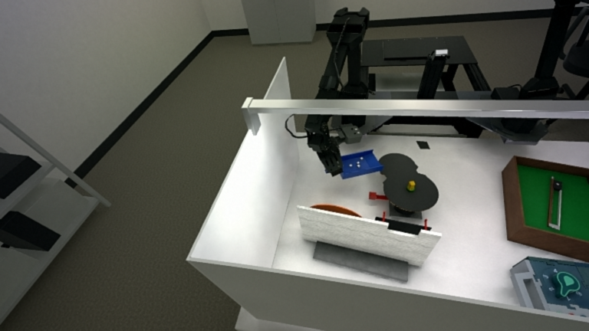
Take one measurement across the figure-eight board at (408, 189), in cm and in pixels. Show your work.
Actual span ≈ 24.3 cm
Endpoints: (380, 158), (427, 209)
Span in pixels = √((427 − 380)² + (209 − 158)²) = 69 px
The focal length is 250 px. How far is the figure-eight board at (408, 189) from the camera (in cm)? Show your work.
Depth = focal length × actual span ÷ span in pixels = 250 × 24.3 ÷ 69 = 88.0 cm
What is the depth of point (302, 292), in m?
0.399
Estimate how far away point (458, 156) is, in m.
1.005
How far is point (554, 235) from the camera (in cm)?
68.3
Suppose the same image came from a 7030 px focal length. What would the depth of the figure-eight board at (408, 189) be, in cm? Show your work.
Depth = focal length × actual span ÷ span in pixels = 7030 × 24.3 ÷ 69 = 2475.8 cm
